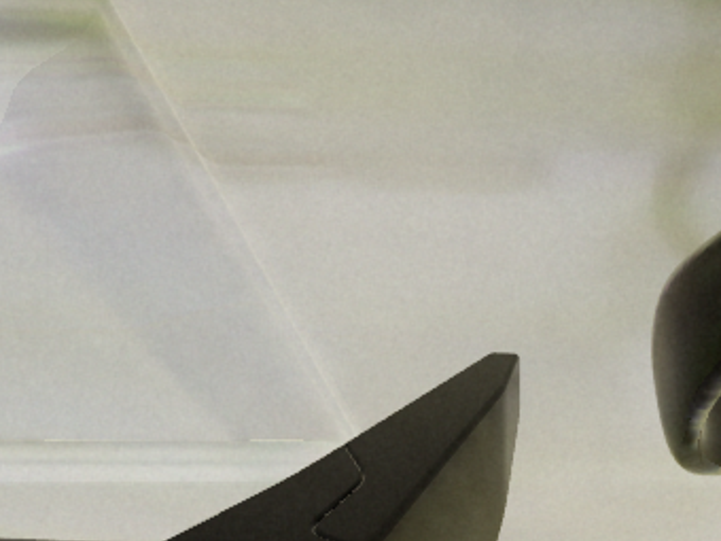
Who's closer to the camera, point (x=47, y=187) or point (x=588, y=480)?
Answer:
point (x=47, y=187)
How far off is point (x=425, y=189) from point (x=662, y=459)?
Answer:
7.1 in
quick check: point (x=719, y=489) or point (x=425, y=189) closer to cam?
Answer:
point (x=425, y=189)
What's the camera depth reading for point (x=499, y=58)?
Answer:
5.0 in
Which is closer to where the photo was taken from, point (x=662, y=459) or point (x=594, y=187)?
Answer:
point (x=594, y=187)
